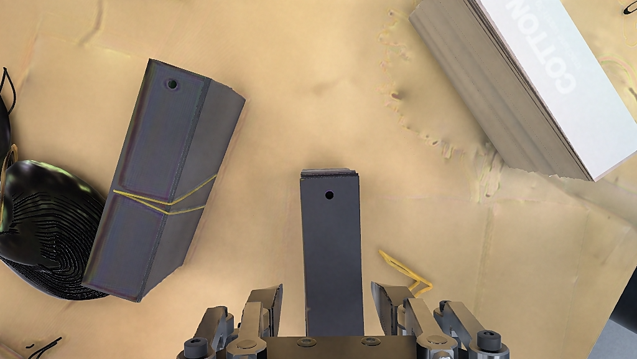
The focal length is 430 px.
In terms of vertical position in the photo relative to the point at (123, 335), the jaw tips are further up.
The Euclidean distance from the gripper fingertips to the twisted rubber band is 4.0 in.
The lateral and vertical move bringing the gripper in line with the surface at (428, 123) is 3.0 in to the right and 3.7 in up.
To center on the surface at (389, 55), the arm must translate right.
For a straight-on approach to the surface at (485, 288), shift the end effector 4.7 in to the right and 1.0 in down.
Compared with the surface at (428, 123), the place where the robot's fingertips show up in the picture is lower.
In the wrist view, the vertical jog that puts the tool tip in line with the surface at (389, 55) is 5.6 in up.
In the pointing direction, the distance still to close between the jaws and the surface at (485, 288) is 3.2 in.
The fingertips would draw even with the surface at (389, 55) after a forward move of 3.1 in.
